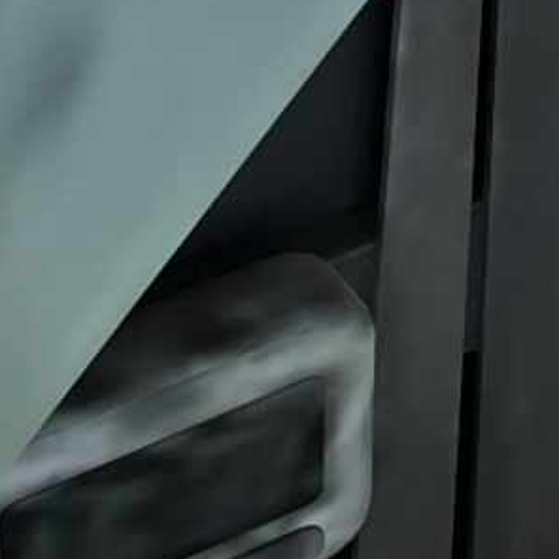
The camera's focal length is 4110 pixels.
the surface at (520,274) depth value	70.2 cm
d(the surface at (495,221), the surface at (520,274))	1.7 cm
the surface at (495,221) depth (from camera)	68.8 cm
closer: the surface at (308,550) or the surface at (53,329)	the surface at (53,329)
